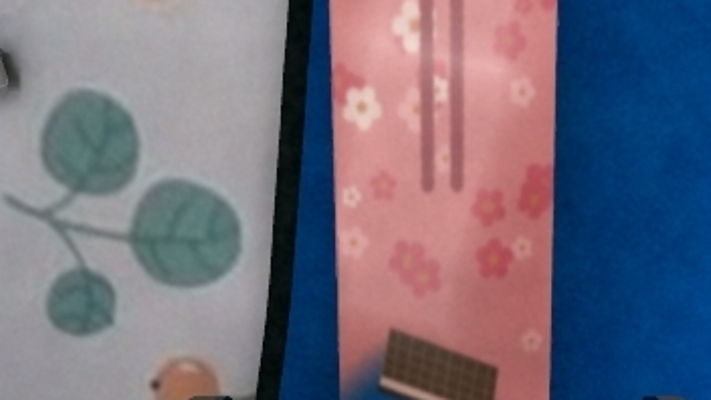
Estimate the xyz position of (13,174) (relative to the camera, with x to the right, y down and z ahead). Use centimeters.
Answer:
(-10.5, -0.8, 19.3)

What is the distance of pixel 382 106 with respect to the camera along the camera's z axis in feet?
0.382

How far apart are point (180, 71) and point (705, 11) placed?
159mm

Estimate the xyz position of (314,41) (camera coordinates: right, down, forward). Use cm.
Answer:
(-1.1, -4.7, 16.6)

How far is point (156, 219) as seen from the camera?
7.34 inches

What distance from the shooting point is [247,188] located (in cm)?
18.1

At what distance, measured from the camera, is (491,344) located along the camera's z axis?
118 mm

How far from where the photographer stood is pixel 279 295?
176 mm

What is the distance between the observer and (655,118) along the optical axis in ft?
0.492

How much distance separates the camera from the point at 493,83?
112 mm

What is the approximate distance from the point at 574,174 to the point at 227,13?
117mm

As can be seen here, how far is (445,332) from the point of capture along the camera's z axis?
4.69 inches

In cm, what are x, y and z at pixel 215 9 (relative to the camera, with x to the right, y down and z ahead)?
(-4.1, -5.8, 17.7)

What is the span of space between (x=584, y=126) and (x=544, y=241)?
0.058m

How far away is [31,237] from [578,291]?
17.4 centimetres

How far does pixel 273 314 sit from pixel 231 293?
17 mm

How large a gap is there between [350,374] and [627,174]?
100 mm

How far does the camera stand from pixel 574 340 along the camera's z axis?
161 mm
